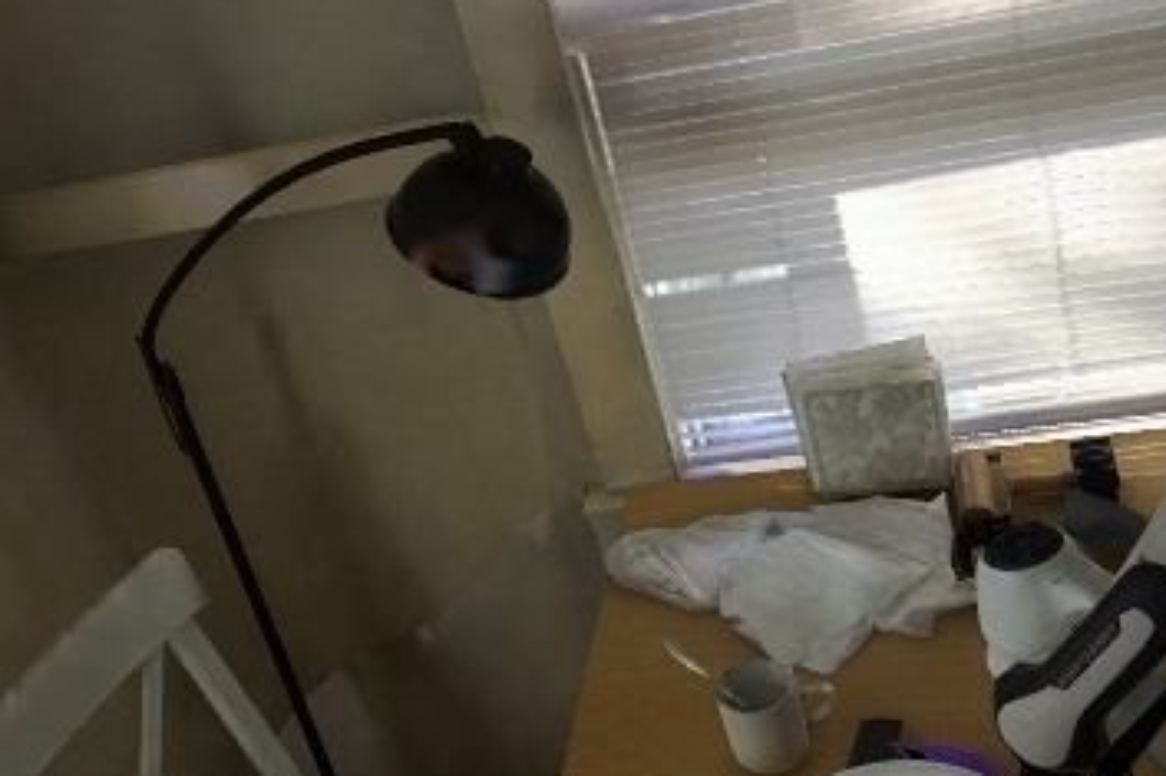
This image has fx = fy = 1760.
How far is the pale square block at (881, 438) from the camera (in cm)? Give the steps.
True span ~ 15.2 cm
Edge pixels: (813, 447), (941, 432)
Span in the image = sqrt((941 - 813)**2 + (447 - 432)**2) = 129 px
Depth = focal length * true span / span in the image = 1760 * 15.2 / 129 = 207.4 cm
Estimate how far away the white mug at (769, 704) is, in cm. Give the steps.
True span ~ 11.1 cm
Edge pixels: (740, 762), (788, 667)
Span in the image = sqrt((788 - 740)**2 + (762 - 667)**2) = 106 px
Depth = focal length * true span / span in the image = 1760 * 11.1 / 106 = 184.3 cm
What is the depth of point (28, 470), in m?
2.409
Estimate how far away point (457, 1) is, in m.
1.974
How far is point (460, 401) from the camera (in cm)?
236.8
